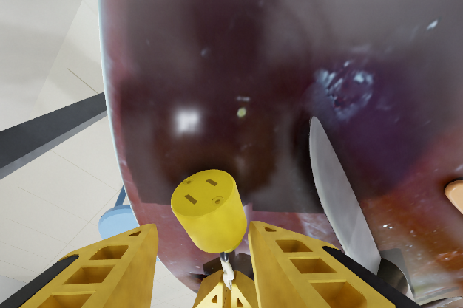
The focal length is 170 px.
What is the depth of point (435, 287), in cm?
15.8
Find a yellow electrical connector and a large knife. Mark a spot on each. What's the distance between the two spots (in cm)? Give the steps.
Yellow electrical connector: pixel (199, 203), depth ~ 7.2 cm
Large knife: pixel (351, 226), depth ~ 9.1 cm
Offset across the image ~ 8.2 cm
Depth offset = 9.1 - 7.2 = 1.9 cm
Distance = sqrt(offset across the image**2 + depth offset**2) = sqrt(8.2**2 + 1.9**2) = 8.4 cm
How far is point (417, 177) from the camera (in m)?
0.088
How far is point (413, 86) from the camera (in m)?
0.064
